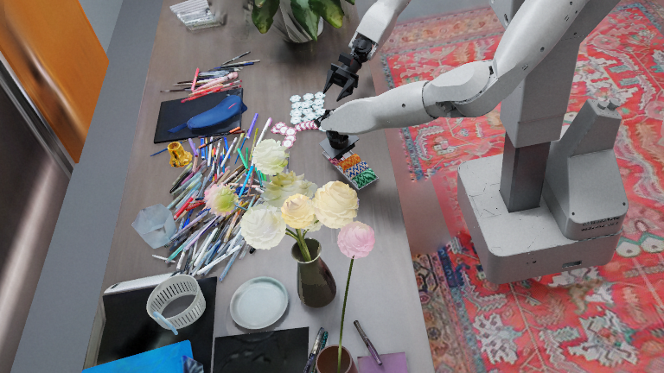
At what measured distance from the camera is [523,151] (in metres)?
2.025

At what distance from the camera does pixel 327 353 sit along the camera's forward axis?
4.428 ft

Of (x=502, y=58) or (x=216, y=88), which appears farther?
(x=216, y=88)

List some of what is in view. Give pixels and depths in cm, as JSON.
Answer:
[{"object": "round dish", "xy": [260, 307], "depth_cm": 156.0}, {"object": "blue pencil case", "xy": [233, 107], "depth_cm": 210.9}, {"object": "pink peony", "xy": [350, 238], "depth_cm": 128.2}, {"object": "black rectangular panel", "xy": [124, 323], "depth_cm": 158.7}]

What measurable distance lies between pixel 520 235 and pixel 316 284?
103.0cm

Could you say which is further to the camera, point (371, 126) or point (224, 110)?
point (224, 110)

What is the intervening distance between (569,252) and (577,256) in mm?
53

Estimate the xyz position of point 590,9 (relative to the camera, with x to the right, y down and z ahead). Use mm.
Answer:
(702, -481, 1604)

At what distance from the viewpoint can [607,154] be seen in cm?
210.0

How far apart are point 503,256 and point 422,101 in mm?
961

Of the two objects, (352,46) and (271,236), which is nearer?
(271,236)

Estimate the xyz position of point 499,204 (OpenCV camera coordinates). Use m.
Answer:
(0.653, 0.069, 2.303)

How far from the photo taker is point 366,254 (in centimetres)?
130.9

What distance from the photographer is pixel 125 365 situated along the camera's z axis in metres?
1.492

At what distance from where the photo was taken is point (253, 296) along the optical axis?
158.6cm

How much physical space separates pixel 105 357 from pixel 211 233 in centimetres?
44.3

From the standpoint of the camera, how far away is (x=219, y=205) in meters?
1.439

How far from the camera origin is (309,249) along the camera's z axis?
1476 mm
